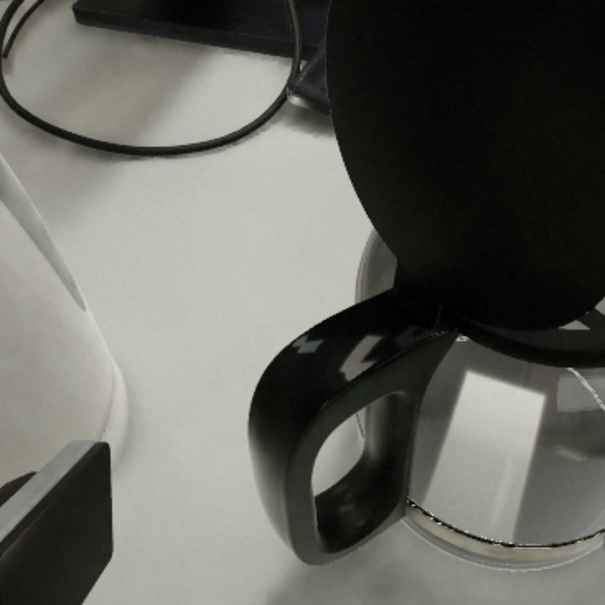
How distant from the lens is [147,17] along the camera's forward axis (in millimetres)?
635

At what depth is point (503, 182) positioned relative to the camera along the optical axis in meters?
0.169

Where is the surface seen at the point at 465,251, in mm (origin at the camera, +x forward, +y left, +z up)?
(193, -45, 14)

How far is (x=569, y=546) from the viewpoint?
294 millimetres

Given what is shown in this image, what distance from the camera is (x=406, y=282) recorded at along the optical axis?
228mm

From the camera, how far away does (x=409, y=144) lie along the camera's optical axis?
7.68 inches

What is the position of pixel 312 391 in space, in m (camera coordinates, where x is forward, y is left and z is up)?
(0.216, -0.004, -0.026)

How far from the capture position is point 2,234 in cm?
26.4

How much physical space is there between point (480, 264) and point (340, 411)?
64 millimetres

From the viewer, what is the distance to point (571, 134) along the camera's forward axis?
0.478 ft

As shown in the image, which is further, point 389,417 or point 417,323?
point 389,417

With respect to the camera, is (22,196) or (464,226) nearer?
(464,226)

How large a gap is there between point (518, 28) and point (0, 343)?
0.211 m

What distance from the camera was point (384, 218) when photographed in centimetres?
22.3

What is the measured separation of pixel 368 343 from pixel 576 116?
10.1cm

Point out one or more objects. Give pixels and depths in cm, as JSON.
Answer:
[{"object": "glass coffee pot", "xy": [525, 292], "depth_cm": 18.0}, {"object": "black cable", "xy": [238, 136], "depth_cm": 53.4}]

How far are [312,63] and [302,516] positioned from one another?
400 mm

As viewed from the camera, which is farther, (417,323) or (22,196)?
(22,196)
